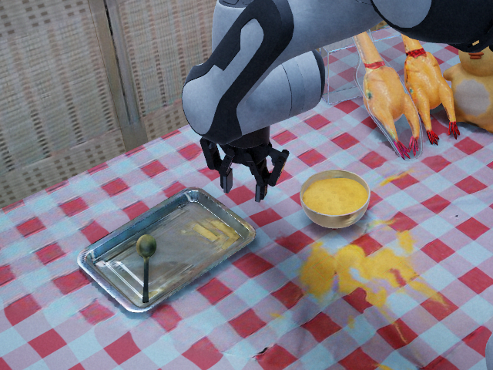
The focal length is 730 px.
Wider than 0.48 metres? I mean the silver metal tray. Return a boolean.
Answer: false
